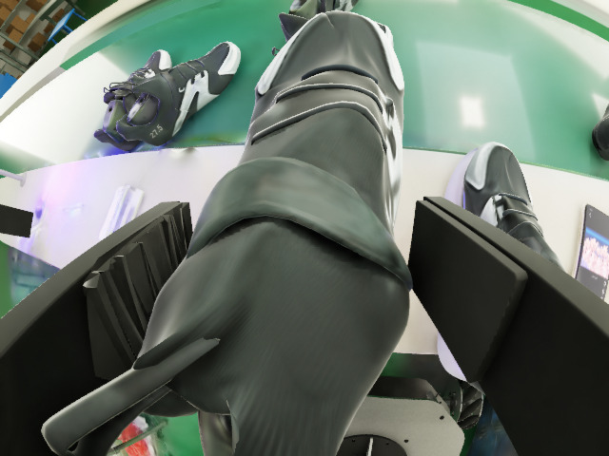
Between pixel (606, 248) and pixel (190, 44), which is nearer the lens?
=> pixel (606, 248)
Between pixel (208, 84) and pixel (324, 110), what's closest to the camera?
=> pixel (324, 110)
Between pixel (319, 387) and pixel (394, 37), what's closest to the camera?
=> pixel (319, 387)
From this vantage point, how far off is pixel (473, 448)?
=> 24.3 inches
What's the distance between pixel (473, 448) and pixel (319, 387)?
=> 44.0 inches
